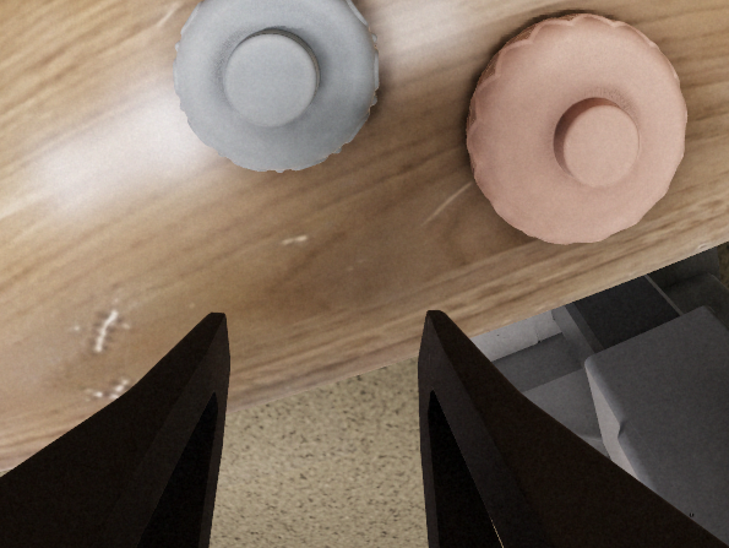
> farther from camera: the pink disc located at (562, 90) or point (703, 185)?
Point (703, 185).
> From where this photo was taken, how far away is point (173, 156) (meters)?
Approximately 0.192m.
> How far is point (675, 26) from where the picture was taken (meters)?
Approximately 0.178m.
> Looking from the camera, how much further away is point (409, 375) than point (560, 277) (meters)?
Approximately 1.084m.
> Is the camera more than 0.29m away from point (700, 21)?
No.
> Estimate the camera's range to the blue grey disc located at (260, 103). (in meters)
Approximately 0.160m.
